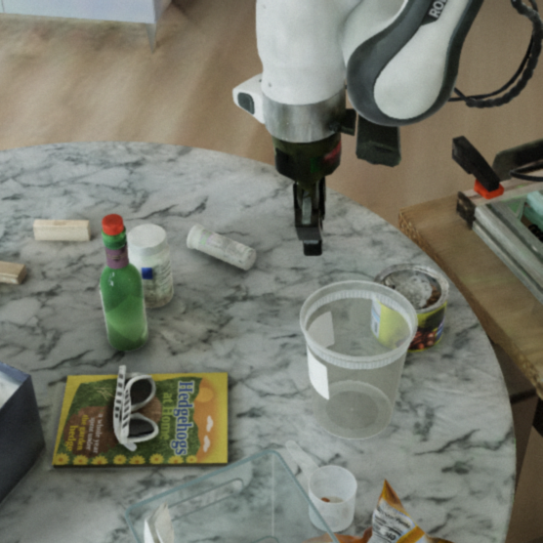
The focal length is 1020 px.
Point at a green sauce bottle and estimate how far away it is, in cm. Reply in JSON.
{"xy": [131, 336], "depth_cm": 118.5}
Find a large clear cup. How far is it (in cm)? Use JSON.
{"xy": [350, 336], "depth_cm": 110.0}
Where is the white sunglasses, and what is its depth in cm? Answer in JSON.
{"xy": [139, 393], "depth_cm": 113.7}
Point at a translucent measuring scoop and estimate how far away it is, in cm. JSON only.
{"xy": [338, 477], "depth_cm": 100.0}
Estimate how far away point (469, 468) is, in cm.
103.7
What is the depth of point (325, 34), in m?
0.99
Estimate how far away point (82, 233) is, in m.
1.36
